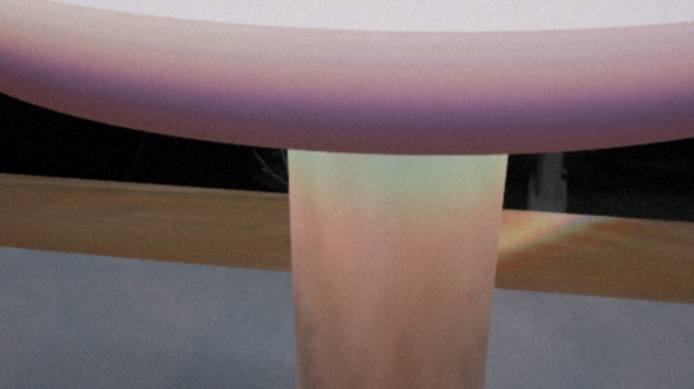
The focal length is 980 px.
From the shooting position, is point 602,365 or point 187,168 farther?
point 187,168

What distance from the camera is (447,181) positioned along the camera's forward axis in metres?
0.094

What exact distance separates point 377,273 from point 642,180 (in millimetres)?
1842

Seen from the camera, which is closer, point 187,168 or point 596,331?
point 596,331

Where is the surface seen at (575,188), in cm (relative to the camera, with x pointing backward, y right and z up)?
(-182.2, 42.5, 1.2)

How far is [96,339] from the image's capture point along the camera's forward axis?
11.41 inches

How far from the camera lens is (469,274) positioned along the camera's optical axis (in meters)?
0.101

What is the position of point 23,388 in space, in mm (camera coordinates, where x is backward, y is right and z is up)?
(-269, -88, -53)

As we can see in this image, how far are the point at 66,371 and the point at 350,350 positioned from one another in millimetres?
193

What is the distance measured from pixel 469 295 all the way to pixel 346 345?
0.046 ft

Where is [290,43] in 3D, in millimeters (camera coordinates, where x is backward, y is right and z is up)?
(-56, -3, 9)

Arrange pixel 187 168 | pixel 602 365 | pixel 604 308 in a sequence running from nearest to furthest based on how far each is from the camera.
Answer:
1. pixel 602 365
2. pixel 604 308
3. pixel 187 168

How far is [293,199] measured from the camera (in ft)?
0.338

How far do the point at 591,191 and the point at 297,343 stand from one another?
175.7 centimetres

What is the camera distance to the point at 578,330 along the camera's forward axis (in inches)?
11.60

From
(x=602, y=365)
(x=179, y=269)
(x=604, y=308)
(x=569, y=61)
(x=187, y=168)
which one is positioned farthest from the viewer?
(x=187, y=168)

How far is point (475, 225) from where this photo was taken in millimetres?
99

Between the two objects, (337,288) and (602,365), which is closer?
(337,288)

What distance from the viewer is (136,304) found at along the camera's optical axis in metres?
0.307

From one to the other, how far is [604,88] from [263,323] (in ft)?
0.814

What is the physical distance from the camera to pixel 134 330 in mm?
294

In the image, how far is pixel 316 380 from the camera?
0.355 ft

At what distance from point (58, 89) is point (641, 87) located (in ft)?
0.118
